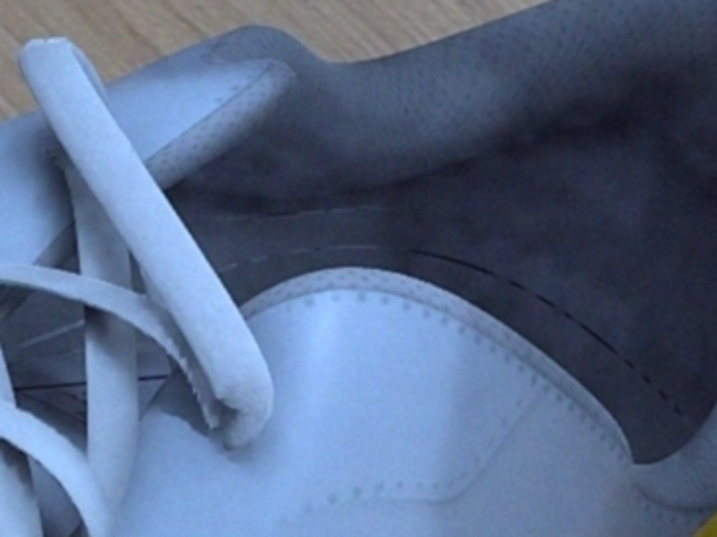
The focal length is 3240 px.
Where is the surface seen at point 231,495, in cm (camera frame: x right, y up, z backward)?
(-1.2, -2.2, -31.0)

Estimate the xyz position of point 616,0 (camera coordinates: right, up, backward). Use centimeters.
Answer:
(3.2, 3.3, -39.9)

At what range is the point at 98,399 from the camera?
1.031ft

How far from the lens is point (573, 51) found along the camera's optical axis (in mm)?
398

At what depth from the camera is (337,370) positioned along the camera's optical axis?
0.313 m

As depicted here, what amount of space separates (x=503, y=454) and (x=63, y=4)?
209 millimetres

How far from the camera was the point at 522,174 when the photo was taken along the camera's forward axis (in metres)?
0.434

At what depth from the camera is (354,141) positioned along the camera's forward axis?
389 mm

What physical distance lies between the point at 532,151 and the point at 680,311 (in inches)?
1.19

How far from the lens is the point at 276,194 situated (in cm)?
40.3

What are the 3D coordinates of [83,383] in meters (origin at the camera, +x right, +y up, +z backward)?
(-0.031, -0.013, -0.365)

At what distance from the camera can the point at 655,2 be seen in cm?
39.7

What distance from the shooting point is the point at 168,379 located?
0.317m

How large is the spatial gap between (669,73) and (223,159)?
60 mm

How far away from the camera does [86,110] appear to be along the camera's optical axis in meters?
0.319
